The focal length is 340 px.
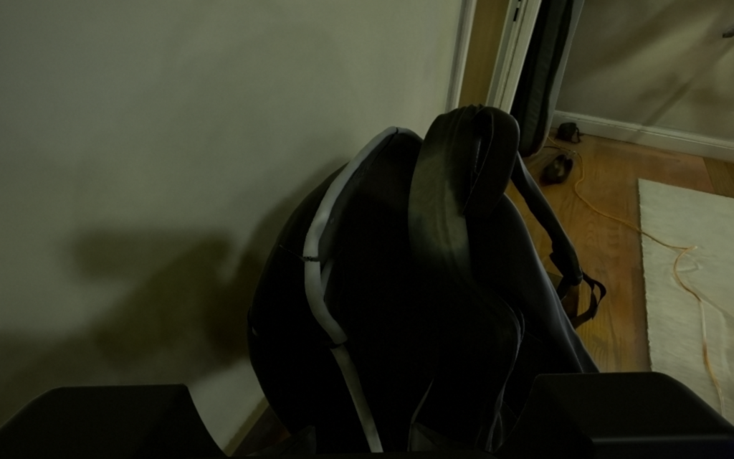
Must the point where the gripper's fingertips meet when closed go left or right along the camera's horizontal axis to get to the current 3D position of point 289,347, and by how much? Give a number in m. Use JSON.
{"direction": "left", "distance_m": 0.047}

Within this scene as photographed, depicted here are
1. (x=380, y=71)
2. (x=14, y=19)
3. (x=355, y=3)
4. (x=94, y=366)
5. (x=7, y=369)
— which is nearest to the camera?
(x=14, y=19)

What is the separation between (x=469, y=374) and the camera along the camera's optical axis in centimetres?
15.7

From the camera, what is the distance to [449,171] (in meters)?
0.203

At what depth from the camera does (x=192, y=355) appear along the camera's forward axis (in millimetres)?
333

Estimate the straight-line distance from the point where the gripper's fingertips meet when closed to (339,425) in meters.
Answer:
0.096

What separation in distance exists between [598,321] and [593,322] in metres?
0.026

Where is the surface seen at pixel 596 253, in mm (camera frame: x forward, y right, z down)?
(1740, 1174, 123)

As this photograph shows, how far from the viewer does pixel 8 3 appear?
15.4 centimetres

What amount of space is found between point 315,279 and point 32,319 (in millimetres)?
176

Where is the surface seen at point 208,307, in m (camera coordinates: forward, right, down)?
(0.331, -0.155, 0.076)

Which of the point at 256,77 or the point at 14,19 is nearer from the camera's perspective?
the point at 14,19

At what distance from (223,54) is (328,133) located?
0.564 ft

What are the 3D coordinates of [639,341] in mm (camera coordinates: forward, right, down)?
(1368, 1099, 452)

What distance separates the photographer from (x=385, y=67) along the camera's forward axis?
49.2 centimetres

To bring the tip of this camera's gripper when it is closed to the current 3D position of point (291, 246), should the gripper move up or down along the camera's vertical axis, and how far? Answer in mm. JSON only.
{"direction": "up", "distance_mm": 76}

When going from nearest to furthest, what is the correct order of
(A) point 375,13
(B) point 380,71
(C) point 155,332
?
1. (C) point 155,332
2. (A) point 375,13
3. (B) point 380,71

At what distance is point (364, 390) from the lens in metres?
0.283

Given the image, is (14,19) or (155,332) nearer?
(14,19)

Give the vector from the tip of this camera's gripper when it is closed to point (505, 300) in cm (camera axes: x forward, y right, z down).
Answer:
(2.2, 6.9, -5.1)

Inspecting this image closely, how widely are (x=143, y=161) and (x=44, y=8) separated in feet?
0.293

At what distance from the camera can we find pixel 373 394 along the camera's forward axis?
293 mm

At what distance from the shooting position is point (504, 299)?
165 millimetres

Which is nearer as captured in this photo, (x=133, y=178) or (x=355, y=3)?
(x=133, y=178)

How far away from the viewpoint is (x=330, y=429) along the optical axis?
225 mm

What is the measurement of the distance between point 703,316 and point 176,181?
1.995 metres

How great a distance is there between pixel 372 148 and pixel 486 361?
0.604ft
